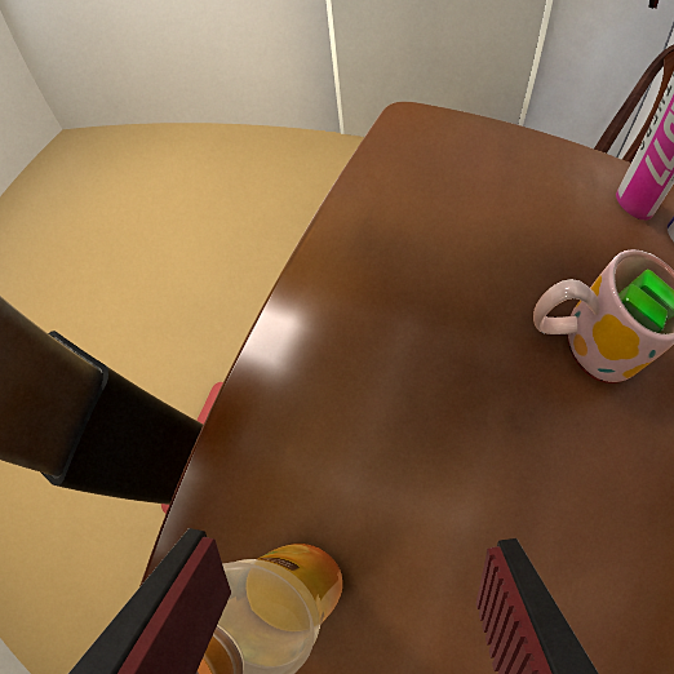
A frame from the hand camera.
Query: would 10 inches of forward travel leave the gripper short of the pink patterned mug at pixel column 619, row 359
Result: No
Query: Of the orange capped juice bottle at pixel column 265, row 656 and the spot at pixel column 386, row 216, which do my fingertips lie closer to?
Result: orange capped juice bottle at pixel column 265, row 656
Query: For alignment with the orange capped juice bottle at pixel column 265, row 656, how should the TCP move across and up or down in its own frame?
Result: 1.5 inches to the left; 2.8 inches down
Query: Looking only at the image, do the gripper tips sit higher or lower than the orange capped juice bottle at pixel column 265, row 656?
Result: Higher
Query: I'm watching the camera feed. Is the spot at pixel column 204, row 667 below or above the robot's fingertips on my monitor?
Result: Below
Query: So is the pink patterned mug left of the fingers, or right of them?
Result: right
